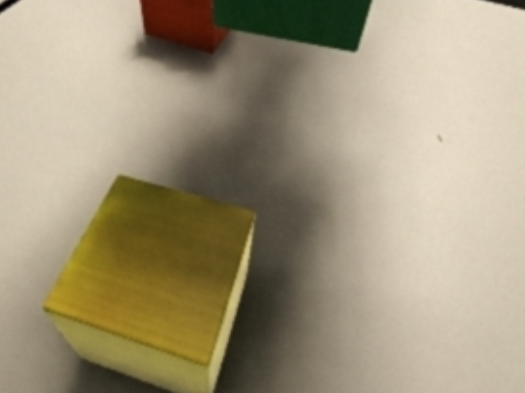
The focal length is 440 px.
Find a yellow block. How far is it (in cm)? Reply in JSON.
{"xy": [185, 266], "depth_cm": 13.3}
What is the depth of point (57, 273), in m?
0.185
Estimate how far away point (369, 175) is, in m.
0.218
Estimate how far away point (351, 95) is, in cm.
25.4
